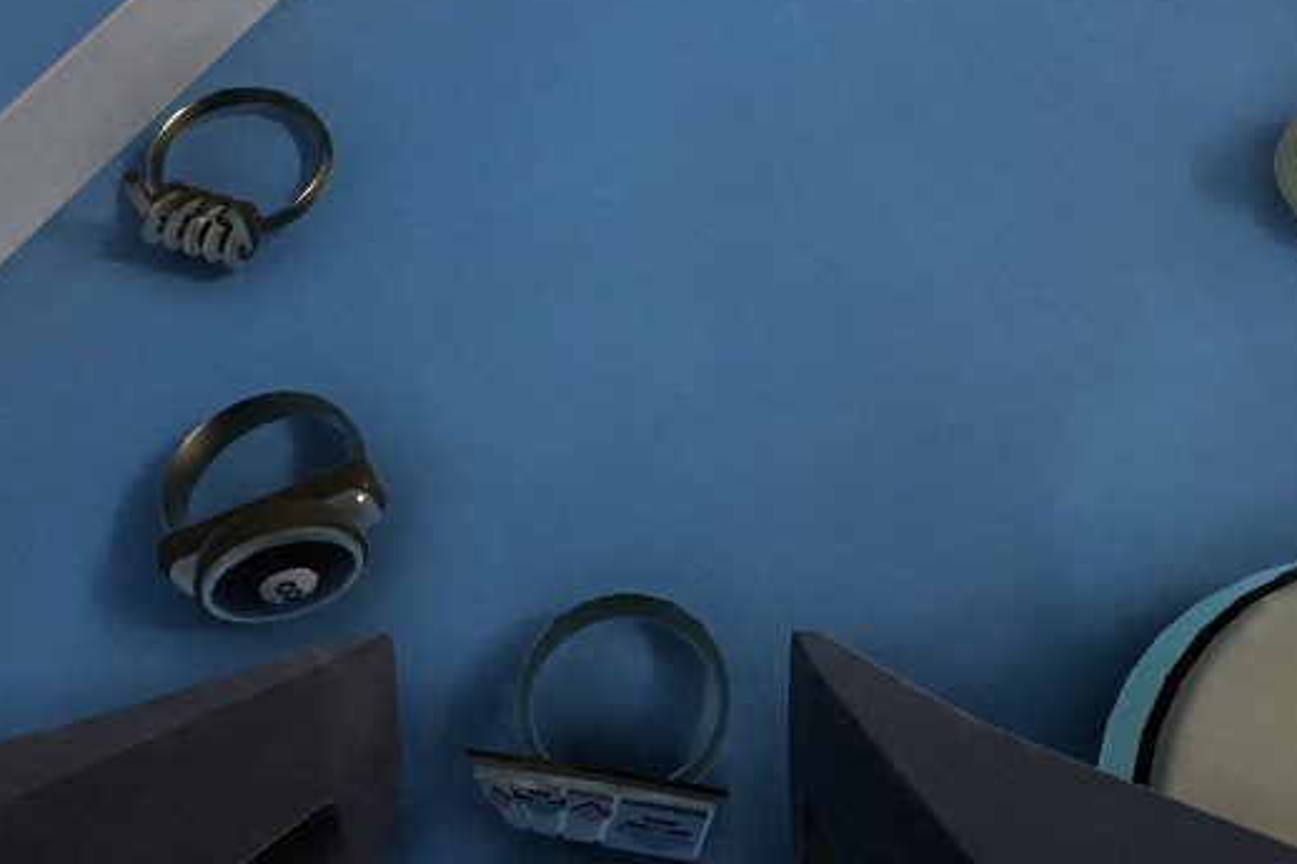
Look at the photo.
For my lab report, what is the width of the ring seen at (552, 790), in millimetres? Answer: To grasp the ring seen at (552, 790), the gripper must open about 19 millimetres.
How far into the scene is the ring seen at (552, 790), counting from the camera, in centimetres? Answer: The z-distance from the camera to the ring seen at (552, 790) is 8.5 centimetres.
